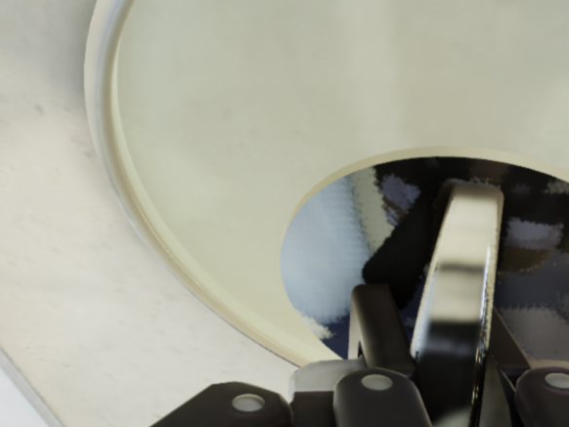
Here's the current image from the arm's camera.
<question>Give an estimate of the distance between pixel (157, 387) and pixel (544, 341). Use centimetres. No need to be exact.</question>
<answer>approximately 18 centimetres</answer>
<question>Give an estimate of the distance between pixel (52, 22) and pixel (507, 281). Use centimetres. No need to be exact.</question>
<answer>approximately 11 centimetres</answer>
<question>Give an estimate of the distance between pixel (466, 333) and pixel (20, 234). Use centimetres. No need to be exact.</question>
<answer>approximately 17 centimetres</answer>
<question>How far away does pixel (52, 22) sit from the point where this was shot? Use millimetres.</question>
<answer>approximately 194 millimetres</answer>
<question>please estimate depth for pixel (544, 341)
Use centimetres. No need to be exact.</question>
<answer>approximately 17 centimetres</answer>
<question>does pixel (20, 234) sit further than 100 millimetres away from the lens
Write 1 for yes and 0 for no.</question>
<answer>1</answer>
